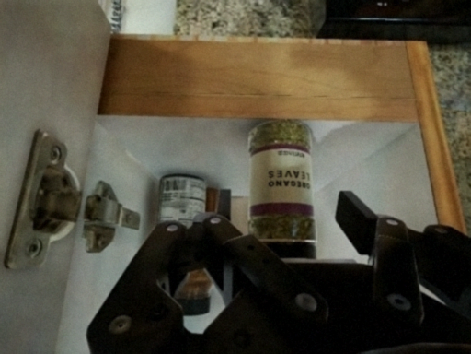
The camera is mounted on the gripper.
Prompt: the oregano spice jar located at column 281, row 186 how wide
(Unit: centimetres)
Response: 4.2 cm.

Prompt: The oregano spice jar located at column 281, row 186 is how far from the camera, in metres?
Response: 0.164 m.

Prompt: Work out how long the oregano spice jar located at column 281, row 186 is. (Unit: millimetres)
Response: 80 mm.

